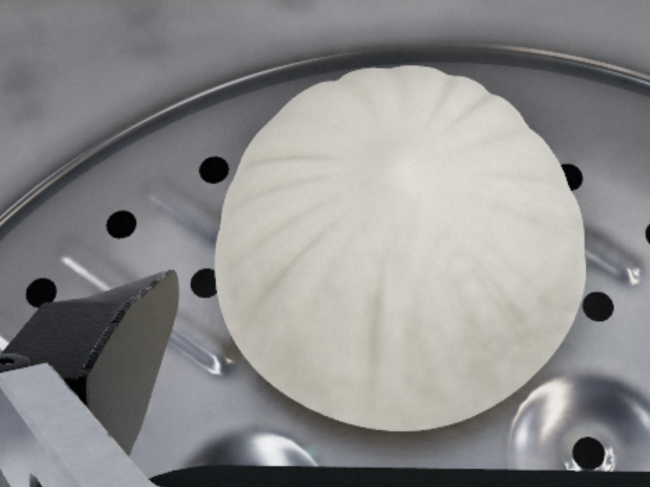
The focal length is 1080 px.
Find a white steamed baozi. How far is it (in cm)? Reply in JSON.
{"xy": [400, 191], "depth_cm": 19.0}
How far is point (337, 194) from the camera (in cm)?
19.6
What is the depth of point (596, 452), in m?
0.28
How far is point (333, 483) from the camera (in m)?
0.10
